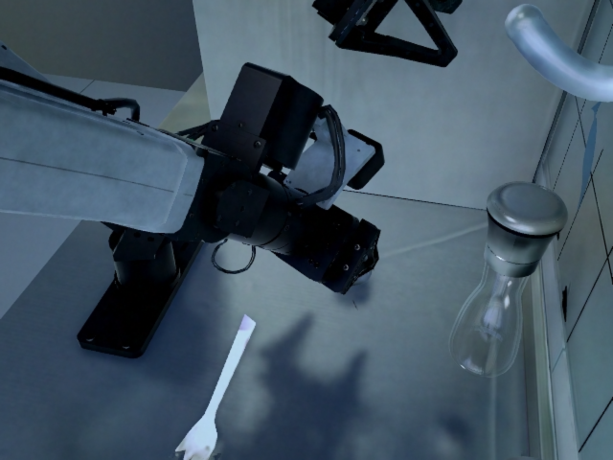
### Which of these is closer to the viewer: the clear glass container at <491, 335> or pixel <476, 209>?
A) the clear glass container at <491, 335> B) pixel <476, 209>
A)

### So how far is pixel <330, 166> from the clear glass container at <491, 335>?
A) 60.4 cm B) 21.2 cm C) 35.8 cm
B)

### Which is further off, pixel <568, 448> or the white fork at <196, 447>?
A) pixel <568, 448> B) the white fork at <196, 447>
B)

